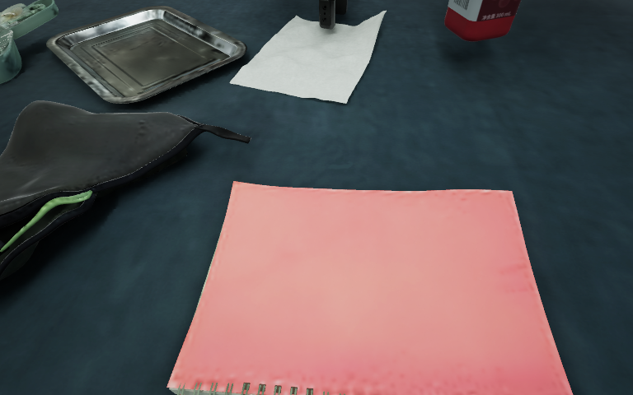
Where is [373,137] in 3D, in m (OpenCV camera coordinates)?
(0.057, -0.060, 0.335)

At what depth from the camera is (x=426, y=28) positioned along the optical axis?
50.3cm

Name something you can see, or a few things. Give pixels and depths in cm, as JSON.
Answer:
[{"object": "steel tray", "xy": [144, 55], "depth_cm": 46.2}, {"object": "white paper sheet", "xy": [321, 71], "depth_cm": 42.1}, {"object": "gray cloth pouch", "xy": [72, 170], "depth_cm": 26.9}]

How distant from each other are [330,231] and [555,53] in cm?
42.1

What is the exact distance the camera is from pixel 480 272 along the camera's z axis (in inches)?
8.44

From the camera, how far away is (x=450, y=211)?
0.793ft

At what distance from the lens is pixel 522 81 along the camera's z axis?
0.397 m

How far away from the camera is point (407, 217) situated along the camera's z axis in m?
0.244

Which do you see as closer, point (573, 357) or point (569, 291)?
point (573, 357)

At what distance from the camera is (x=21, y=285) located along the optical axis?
0.237 m

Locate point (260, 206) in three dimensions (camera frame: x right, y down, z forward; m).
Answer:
(-0.042, 0.007, 0.257)

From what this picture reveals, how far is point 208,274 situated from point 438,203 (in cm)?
16.9

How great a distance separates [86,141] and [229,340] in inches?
8.57

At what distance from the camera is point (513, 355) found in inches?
7.26

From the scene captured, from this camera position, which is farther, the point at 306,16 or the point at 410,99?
the point at 306,16

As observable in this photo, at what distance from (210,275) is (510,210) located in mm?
211

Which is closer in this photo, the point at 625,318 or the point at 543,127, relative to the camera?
the point at 625,318

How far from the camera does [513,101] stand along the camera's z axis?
370mm
